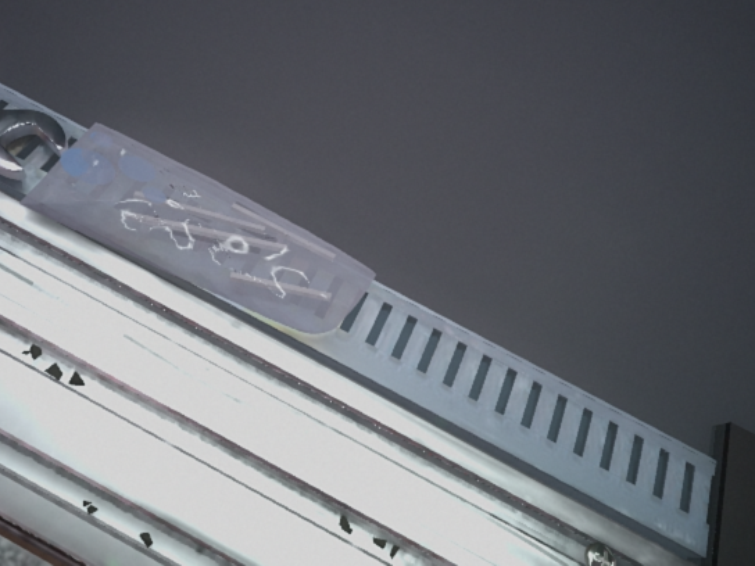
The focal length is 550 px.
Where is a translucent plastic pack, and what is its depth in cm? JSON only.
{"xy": [275, 273], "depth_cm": 20.1}
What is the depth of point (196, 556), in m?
0.178
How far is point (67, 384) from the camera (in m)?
0.192
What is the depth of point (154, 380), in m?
0.190
